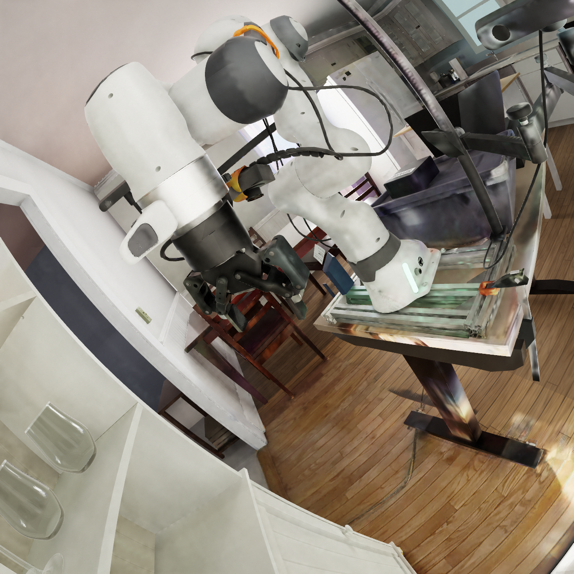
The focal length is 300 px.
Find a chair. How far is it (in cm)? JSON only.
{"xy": [264, 323], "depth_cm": 220.2}
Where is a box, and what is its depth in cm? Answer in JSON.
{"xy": [425, 174], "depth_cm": 72.9}
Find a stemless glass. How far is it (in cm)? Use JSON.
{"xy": [71, 452], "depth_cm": 29.2}
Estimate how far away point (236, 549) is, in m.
0.342
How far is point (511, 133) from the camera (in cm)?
56.5
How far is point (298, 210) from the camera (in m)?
0.595
